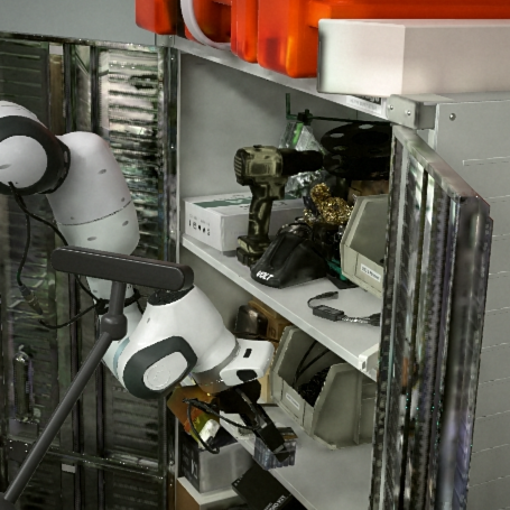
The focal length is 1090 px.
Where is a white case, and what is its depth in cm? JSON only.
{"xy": [480, 48], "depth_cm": 151.9}
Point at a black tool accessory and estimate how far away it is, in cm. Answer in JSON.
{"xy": [272, 270], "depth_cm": 200.0}
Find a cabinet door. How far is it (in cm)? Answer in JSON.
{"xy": [424, 363], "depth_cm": 128.0}
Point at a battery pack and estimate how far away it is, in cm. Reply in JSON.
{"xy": [271, 461], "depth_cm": 176.5}
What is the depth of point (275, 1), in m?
1.552
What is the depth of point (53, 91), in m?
2.218
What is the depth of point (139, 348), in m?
1.598
